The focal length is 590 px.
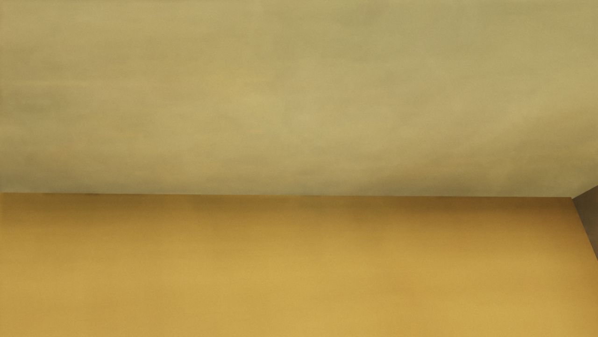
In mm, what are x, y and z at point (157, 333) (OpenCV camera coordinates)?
(-25, 30, 107)

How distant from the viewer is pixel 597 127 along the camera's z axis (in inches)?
4.58

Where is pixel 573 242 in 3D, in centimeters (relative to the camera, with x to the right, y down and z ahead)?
(6.8, 1.8, 14.7)

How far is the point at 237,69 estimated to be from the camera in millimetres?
84

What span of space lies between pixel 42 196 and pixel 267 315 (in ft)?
0.16

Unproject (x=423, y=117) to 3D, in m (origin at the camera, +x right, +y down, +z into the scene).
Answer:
(0.022, -0.009, 0.104)

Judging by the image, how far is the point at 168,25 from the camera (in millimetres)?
73

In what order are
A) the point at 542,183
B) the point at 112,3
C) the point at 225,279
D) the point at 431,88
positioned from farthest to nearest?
1. the point at 542,183
2. the point at 225,279
3. the point at 431,88
4. the point at 112,3

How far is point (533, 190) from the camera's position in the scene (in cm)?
14.6

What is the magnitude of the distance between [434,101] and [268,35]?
0.114 ft

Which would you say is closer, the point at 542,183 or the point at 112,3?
the point at 112,3

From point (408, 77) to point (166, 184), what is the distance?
0.174 feet

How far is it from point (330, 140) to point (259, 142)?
1.3 cm

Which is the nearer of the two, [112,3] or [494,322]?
[112,3]

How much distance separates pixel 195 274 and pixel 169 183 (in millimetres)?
18

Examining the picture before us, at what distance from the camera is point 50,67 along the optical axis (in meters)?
0.08

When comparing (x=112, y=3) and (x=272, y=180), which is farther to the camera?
(x=272, y=180)

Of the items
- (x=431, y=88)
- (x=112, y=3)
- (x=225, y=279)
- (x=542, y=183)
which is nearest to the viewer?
(x=112, y=3)

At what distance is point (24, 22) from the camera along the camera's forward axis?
0.07 meters

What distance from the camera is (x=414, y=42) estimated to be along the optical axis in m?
0.08

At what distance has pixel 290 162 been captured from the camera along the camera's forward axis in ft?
0.38

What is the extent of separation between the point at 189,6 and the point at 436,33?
34mm

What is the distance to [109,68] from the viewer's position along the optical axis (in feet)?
0.26
